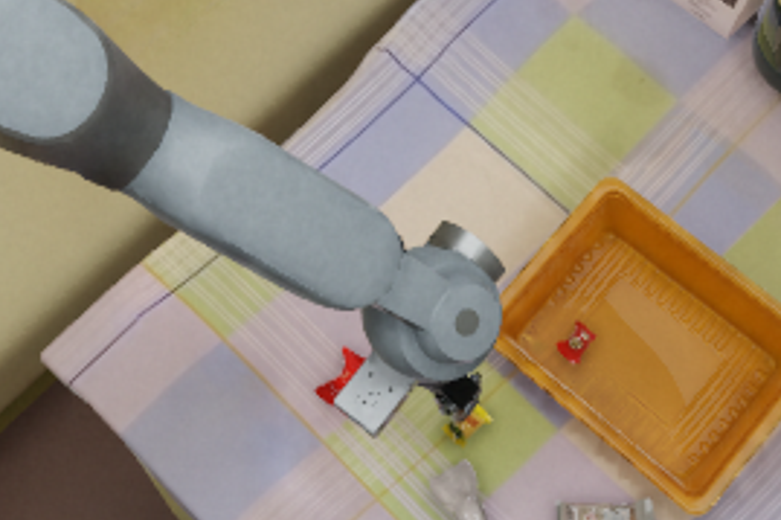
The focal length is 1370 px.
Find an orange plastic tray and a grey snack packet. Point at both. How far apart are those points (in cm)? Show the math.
Orange plastic tray: pixel (683, 373), depth ~ 129.7 cm
Grey snack packet: pixel (579, 515), depth ~ 124.0 cm
Difference across the image ~ 16.3 cm
Depth difference = 129.7 - 124.0 = 5.7 cm
Straight-line distance = sqrt(difference across the image**2 + depth difference**2) = sqrt(16.3**2 + 5.7**2) = 17.3 cm
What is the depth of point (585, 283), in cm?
133.3
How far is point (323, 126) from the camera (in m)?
1.411
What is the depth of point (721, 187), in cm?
136.2
